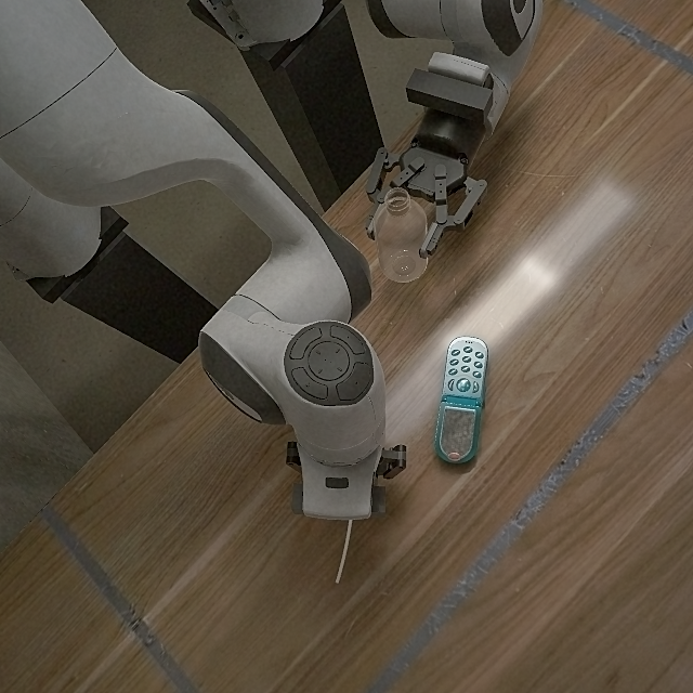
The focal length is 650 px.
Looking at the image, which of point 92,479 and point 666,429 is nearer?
point 666,429

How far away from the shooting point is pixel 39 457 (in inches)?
62.67

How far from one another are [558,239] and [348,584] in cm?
51.3

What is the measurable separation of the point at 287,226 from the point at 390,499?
1.310ft

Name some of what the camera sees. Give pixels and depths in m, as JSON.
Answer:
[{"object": "clear dispenser bottle", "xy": [402, 260], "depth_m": 0.738}, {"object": "blue phone", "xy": [463, 412], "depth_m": 0.794}]

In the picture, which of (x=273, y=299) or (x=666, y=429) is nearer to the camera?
(x=273, y=299)

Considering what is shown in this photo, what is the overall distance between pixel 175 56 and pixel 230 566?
6.317 feet

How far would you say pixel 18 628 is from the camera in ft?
2.85

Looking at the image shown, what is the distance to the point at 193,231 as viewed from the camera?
200.9 cm

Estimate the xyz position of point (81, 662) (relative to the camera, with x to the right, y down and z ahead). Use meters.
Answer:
(-0.340, 0.405, 0.837)

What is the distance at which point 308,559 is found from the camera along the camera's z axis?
2.661 ft

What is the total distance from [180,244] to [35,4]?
165.8 cm

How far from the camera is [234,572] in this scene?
2.711 feet

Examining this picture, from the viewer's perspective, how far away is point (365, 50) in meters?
2.06

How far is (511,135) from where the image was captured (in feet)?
2.98

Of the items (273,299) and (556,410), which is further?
(556,410)

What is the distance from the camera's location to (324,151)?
125.6cm

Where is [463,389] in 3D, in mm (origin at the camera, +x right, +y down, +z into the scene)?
(145, 53, 806)
